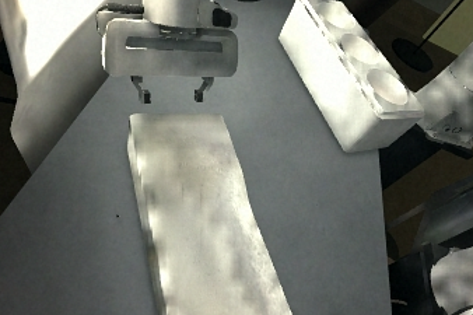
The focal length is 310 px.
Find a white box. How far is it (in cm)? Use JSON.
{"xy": [343, 74], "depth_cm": 67.4}
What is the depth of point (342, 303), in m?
0.504
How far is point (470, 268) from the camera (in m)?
0.524
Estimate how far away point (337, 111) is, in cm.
70.2
